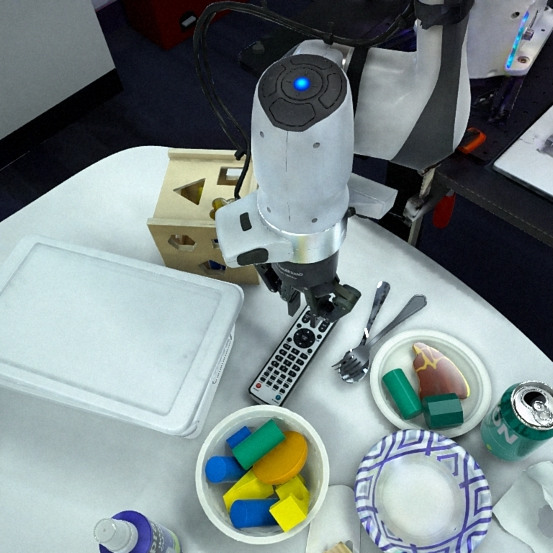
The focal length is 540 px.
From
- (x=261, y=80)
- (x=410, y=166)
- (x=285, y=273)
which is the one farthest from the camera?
(x=285, y=273)

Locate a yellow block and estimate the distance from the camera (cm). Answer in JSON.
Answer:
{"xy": [291, 516], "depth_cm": 58.0}

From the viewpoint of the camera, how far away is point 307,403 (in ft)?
2.36

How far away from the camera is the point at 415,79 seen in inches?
17.67

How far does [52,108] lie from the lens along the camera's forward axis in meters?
2.07

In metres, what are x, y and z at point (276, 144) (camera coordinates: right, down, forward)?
(0.000, -0.101, 0.417)

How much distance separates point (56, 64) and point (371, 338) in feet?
5.80

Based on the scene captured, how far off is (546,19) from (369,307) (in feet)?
1.65

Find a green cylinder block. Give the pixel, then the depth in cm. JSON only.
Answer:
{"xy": [398, 389], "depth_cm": 69.1}

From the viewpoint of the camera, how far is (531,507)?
63.3 cm

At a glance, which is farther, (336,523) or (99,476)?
(99,476)

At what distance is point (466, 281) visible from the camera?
5.451 ft

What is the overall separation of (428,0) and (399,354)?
469 mm

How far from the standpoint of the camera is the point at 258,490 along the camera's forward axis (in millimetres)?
632

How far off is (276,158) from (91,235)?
56.5cm

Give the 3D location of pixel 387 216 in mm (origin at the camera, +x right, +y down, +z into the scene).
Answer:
(205, -112, 1008)

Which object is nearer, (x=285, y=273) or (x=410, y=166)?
(x=410, y=166)

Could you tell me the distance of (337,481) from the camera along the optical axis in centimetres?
66.5

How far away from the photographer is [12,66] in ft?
6.15

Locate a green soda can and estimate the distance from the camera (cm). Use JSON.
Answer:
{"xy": [514, 419], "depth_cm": 57.7}
